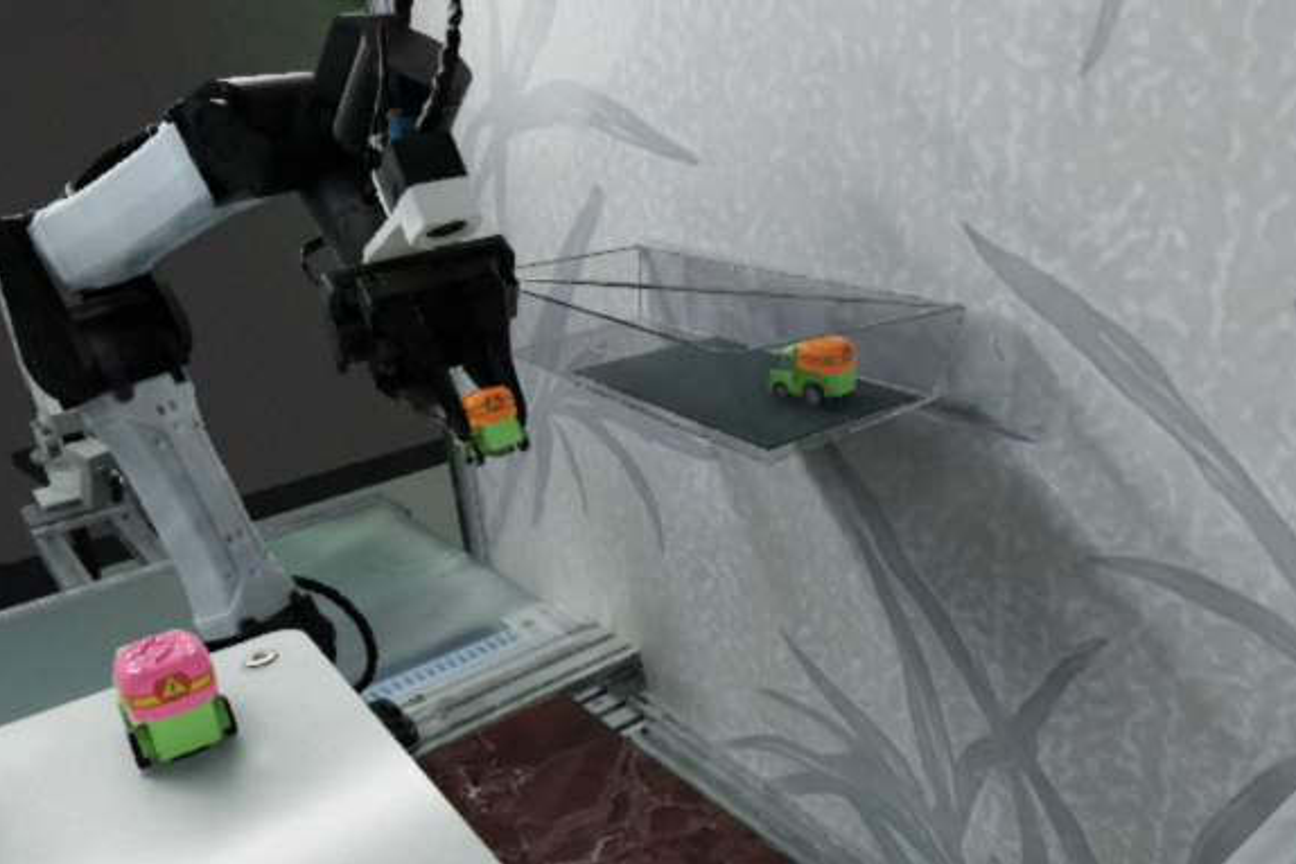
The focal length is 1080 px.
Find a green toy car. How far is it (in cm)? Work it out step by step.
Pixel: (488, 418)
Edge pixels: (474, 390), (497, 457)
Span in pixels = sqrt((497 - 474)^2 + (457 - 390)^2) = 71 px
Physical span ≈ 3.6 cm
Distance = focal length * physical span / span in pixels = 1080 * 3.6 / 71 = 54.8 cm
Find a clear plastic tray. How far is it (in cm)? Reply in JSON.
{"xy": [642, 330], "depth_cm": 59.8}
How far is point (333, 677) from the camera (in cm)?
37.4
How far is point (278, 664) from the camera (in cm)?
38.5
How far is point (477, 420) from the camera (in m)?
0.546
